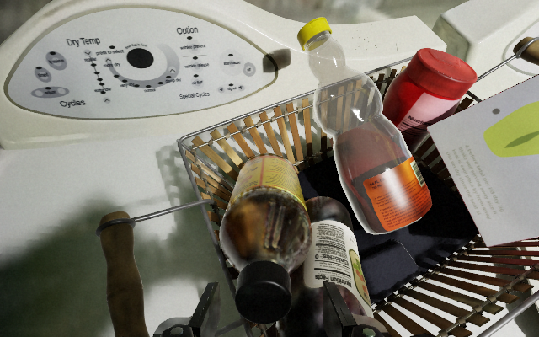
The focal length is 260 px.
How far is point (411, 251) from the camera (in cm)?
28.1
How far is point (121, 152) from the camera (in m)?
0.37
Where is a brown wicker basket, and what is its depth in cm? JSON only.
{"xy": [120, 300], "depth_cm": 14.8}
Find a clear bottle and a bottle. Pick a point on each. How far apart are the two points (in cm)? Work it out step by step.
Clear bottle: at (357, 123), depth: about 25.7 cm
Bottle: at (272, 193), depth: about 18.5 cm
Gap across the image: about 10.6 cm
Depth gap = 25.7 - 18.5 = 7.2 cm
Total distance = sqrt(gap across the image^2 + depth gap^2) = sqrt(10.6^2 + 7.2^2) = 12.8 cm
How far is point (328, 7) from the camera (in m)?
0.63
